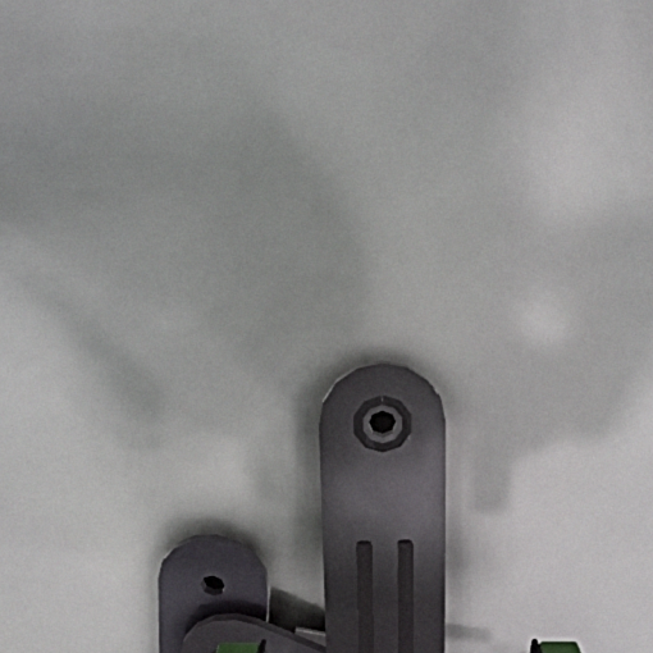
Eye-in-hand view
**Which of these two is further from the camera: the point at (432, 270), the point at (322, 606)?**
The point at (322, 606)

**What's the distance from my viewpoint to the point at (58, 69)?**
12.0 centimetres

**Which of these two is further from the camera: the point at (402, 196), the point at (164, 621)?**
The point at (164, 621)

